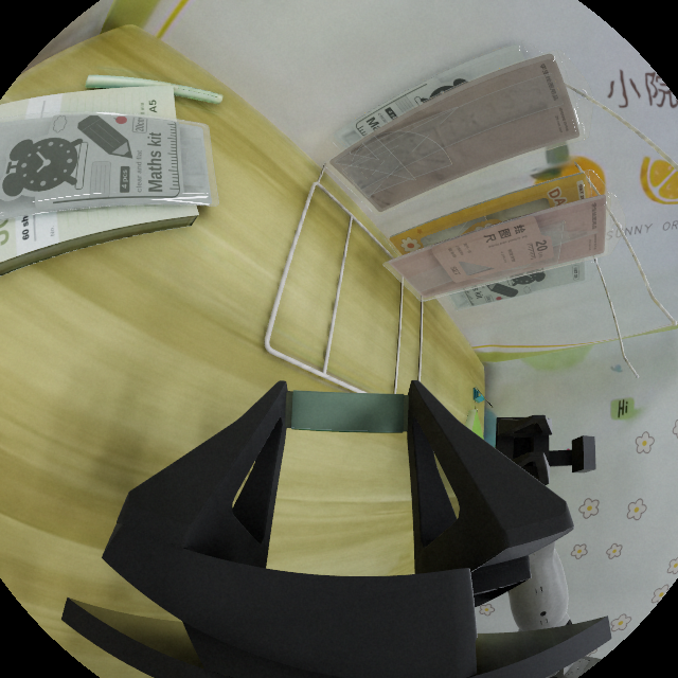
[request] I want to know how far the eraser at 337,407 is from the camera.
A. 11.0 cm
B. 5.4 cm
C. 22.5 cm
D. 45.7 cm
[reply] A.
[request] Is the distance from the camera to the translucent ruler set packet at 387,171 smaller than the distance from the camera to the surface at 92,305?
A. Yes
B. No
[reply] B.
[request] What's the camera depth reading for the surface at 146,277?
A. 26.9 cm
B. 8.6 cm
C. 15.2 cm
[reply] C.
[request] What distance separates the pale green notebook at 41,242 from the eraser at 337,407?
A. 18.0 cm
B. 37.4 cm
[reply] A.
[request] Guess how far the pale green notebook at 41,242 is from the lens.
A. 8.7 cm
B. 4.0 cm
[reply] A.
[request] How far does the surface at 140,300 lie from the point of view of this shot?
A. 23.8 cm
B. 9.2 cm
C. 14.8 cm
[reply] C.
